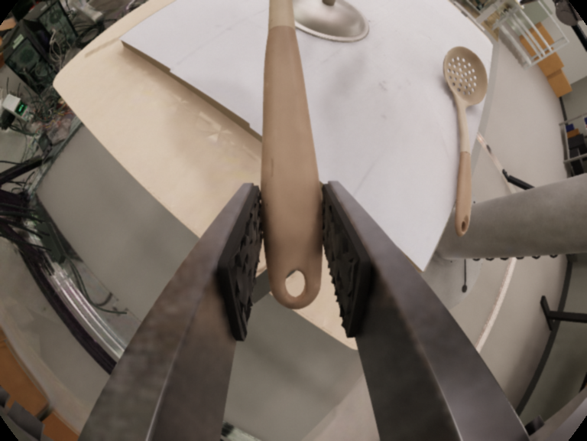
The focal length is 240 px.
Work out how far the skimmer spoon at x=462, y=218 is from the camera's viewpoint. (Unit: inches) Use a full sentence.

Measured from the camera, the skimmer spoon at x=462, y=218 is 9.9 inches away.

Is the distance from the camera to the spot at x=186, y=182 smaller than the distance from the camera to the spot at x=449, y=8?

yes

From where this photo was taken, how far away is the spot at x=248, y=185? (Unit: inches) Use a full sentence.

In camera coordinates, the spot at x=248, y=185 has a depth of 3.3 inches.

